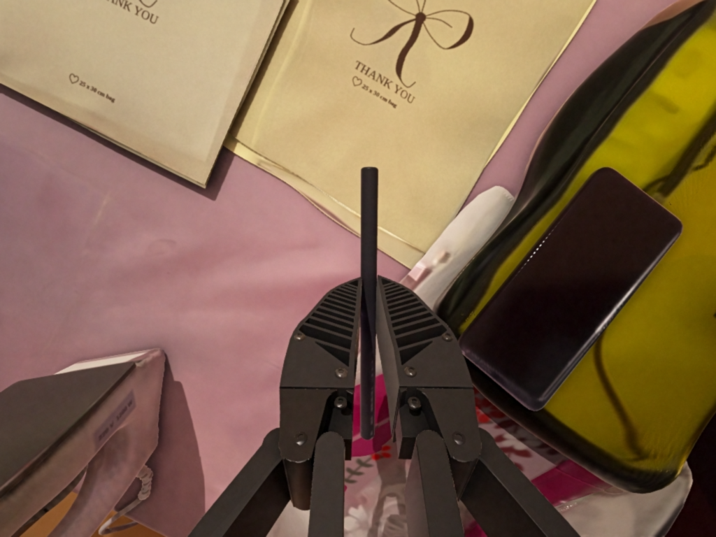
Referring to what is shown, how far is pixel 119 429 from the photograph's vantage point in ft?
0.877

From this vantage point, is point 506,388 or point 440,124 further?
point 440,124

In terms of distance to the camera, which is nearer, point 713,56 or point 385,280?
point 385,280

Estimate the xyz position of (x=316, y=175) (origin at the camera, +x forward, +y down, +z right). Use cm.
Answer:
(28.4, -9.1, -4.1)

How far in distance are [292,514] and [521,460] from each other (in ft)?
0.776

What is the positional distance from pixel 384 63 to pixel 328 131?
8.1cm

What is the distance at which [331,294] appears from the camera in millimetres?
126

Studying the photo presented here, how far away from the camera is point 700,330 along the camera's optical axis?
0.226 m

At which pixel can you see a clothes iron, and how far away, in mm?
(36,465), 177 mm

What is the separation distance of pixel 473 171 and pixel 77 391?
0.392 metres

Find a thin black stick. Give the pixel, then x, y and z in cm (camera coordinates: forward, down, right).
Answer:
[370, 224], at (13.3, -2.0, 0.6)

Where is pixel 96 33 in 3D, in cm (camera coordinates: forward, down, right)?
(26.0, -21.0, -23.4)

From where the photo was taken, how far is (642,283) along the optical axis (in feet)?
0.730

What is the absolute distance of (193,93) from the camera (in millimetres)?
265

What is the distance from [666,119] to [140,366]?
489mm

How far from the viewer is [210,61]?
26.2 cm

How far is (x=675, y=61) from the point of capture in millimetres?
221

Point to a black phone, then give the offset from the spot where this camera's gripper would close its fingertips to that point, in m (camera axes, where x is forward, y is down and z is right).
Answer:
[514, 335], offset (0.075, 0.035, 0.112)

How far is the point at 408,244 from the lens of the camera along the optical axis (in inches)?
11.56

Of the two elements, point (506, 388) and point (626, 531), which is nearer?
point (506, 388)
